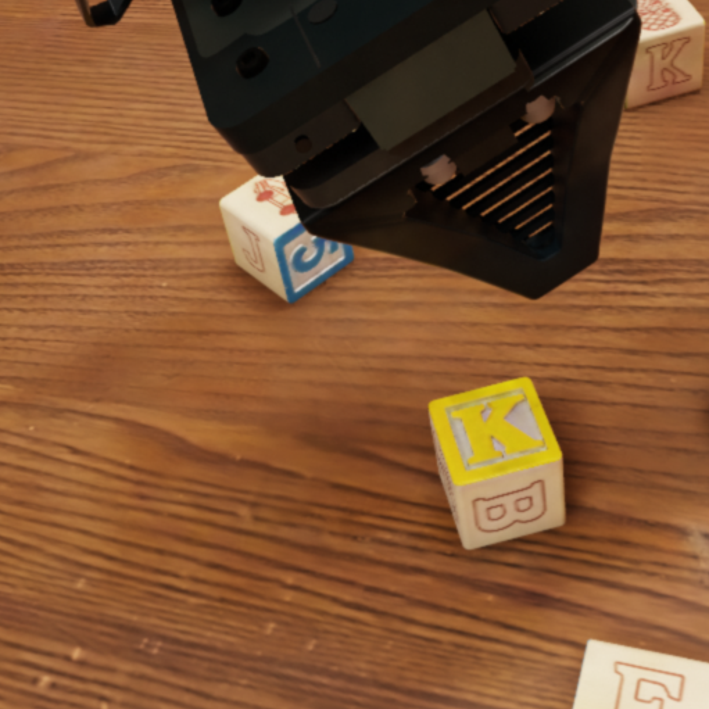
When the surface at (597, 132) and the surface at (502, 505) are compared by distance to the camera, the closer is the surface at (597, 132).
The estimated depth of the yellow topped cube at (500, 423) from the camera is 33.8 cm.
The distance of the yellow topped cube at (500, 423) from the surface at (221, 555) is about 8.8 cm.
